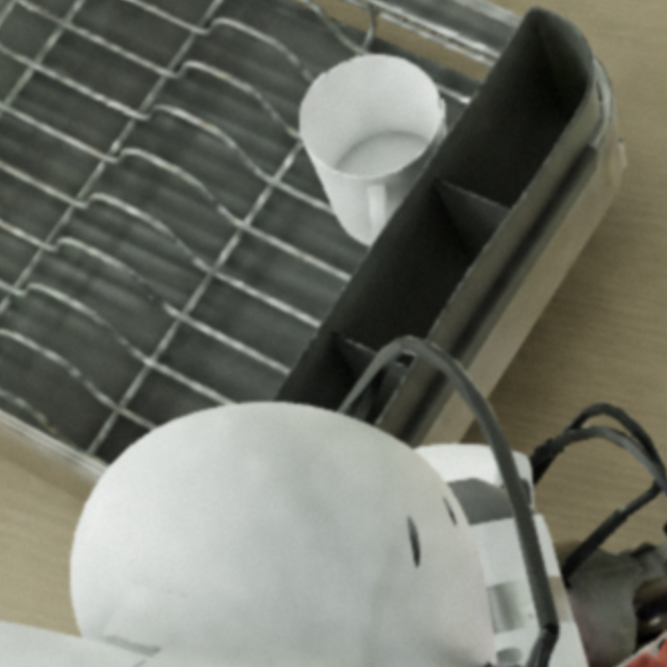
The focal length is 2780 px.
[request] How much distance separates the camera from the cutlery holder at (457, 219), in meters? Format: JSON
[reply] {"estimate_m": 1.41}
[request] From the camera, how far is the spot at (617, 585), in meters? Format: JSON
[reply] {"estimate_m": 1.25}
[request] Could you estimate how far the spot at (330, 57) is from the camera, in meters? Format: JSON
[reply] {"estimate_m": 1.55}
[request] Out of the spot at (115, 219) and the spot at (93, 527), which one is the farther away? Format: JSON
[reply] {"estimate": "spot at (115, 219)"}
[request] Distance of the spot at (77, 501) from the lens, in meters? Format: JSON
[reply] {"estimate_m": 1.49}
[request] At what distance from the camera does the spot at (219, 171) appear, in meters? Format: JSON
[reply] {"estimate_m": 1.53}
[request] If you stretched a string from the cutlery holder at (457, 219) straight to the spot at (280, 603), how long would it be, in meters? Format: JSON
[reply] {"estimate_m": 0.67}
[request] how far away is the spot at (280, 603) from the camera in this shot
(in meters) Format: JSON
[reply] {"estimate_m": 0.75}
